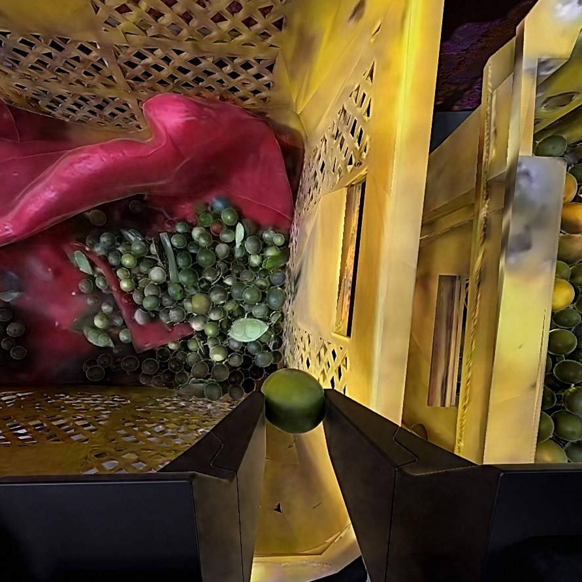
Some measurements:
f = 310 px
(1) What planar move lines the claw up with the yellow crate at pixel <324, 24>, no forward motion in centimetres? Use signs: + is right and down.
Solution: [+3.2, -19.7]
